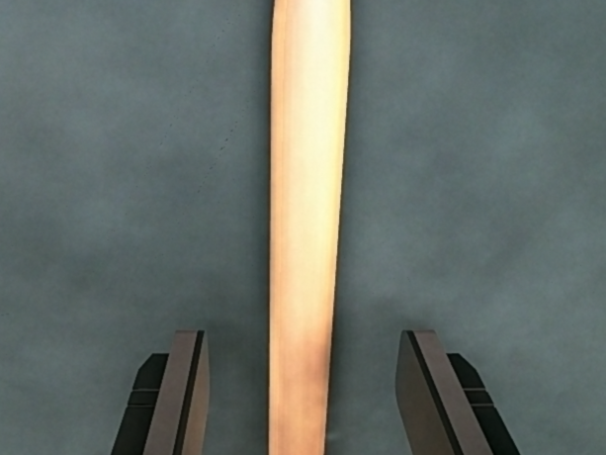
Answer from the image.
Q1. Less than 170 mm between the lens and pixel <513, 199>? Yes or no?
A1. Yes.

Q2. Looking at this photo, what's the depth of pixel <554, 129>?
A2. 119 mm.

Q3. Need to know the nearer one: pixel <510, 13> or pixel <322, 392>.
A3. Pixel <510, 13>.

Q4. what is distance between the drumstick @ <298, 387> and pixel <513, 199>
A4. 68 mm.

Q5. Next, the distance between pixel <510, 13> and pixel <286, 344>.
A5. 87 mm.

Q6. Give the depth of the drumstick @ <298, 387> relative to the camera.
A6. 132 mm.

